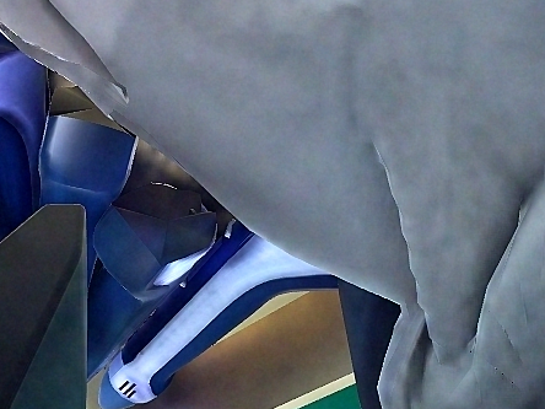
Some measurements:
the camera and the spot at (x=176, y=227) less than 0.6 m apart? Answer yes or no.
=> Yes.
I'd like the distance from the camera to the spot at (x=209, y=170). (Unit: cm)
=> Roughly 7.4 cm.
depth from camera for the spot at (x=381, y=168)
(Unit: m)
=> Roughly 0.064 m.
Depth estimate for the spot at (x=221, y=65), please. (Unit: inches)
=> Roughly 2.5 in.
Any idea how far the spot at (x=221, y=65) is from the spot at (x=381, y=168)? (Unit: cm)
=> Roughly 1.1 cm.
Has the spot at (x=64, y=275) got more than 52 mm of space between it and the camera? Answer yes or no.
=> Yes.
